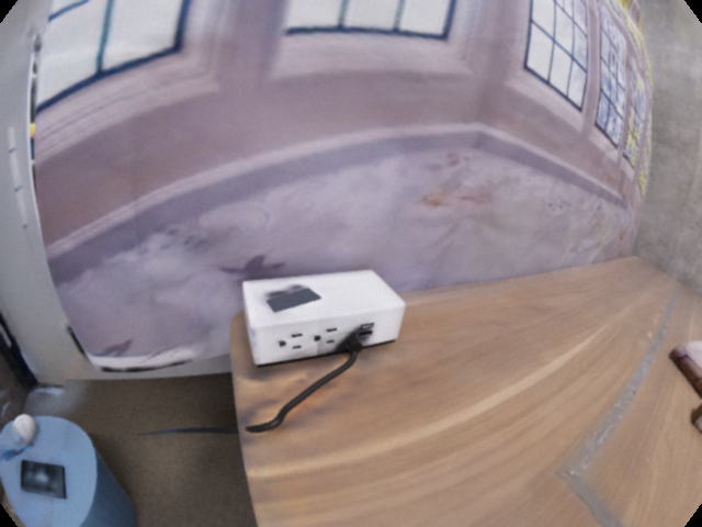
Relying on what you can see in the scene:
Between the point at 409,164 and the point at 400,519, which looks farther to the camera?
the point at 409,164

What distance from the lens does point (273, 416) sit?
18.9 centimetres

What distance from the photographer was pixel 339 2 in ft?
0.582

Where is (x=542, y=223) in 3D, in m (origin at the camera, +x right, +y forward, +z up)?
(0.310, 0.402, 0.065)

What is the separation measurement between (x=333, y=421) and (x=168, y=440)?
1.095 metres

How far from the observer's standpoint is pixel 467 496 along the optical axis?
0.140 meters

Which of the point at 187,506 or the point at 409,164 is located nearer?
the point at 409,164

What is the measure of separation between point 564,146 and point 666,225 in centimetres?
103.7

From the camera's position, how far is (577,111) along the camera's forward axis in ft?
1.016

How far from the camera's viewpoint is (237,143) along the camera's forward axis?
0.214 meters

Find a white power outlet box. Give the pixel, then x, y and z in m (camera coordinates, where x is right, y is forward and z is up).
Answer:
(295, 317), at (-0.043, 0.224, -0.042)

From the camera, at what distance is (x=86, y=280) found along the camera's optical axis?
0.186 metres

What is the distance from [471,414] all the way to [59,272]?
384 millimetres

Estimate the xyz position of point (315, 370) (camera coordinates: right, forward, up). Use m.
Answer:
(-0.030, 0.238, -0.091)

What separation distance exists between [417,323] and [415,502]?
0.653ft

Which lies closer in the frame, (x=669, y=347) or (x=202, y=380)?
(x=669, y=347)

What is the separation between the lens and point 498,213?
14.16 inches

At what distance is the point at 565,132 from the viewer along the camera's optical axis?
320 mm
